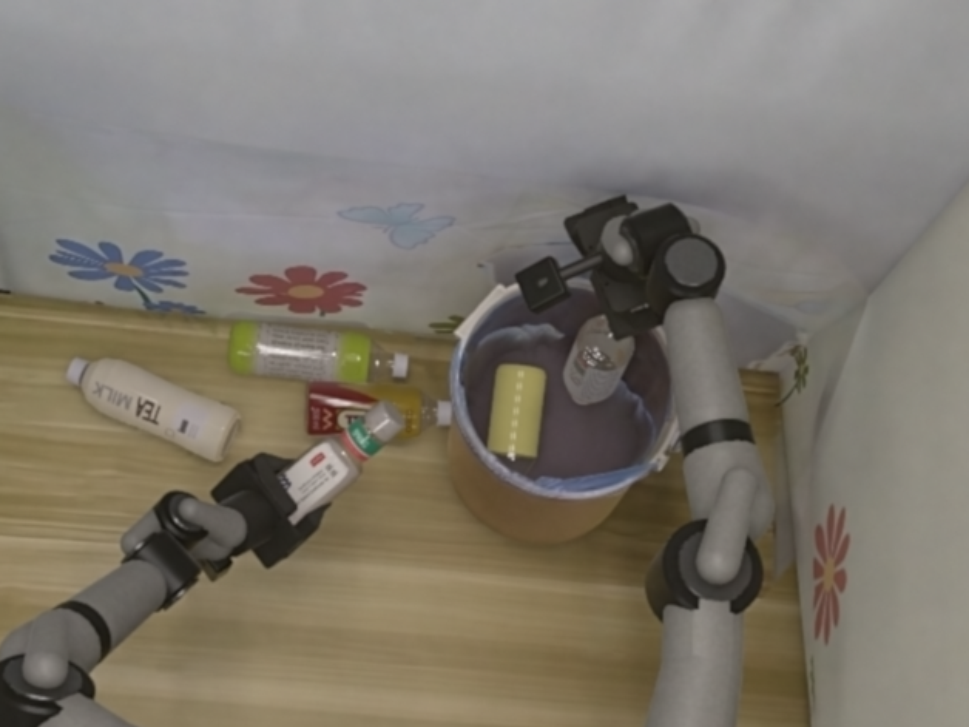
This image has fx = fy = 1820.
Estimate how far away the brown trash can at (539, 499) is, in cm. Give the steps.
Real size ≈ 19.2 cm
Edge pixels: (447, 462), (598, 523)
Size in pixels = √((598 - 447)² + (523 - 462)²) = 163 px
Depth = focal length · real size / size in pixels = 1820 · 19.2 / 163 = 214.4 cm
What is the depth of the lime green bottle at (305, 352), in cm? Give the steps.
Real size ≈ 19.8 cm
Edge pixels: (228, 345), (394, 360)
Size in pixels = √((394 - 228)² + (360 - 345)²) = 167 px
Depth = focal length · real size / size in pixels = 1820 · 19.8 / 167 = 215.8 cm
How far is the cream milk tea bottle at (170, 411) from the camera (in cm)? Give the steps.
Real size ≈ 19.3 cm
Edge pixels: (81, 373), (234, 439)
Size in pixels = √((234 - 81)² + (439 - 373)²) = 167 px
Depth = focal length · real size / size in pixels = 1820 · 19.3 / 167 = 210.3 cm
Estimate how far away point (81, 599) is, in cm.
162.8
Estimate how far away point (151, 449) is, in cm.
218.7
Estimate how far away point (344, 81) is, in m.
1.591
